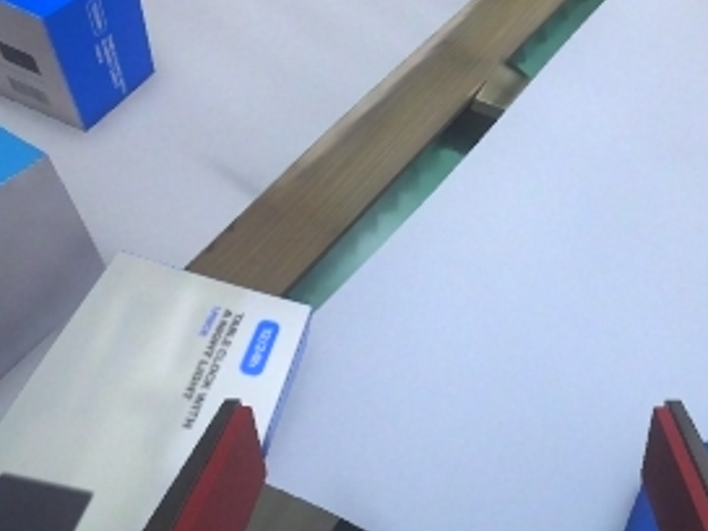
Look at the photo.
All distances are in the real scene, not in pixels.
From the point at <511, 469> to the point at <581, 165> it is two hundred seventy-seven millimetres.
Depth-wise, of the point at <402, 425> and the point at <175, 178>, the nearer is the point at <402, 425>.
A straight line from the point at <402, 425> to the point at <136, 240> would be two hundred millimetres long.
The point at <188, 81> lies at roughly four hundred twenty-seven millimetres from the camera.
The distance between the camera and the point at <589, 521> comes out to three hundred twenty-two millimetres.
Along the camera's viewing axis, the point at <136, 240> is three hundred sixty-five millimetres out.
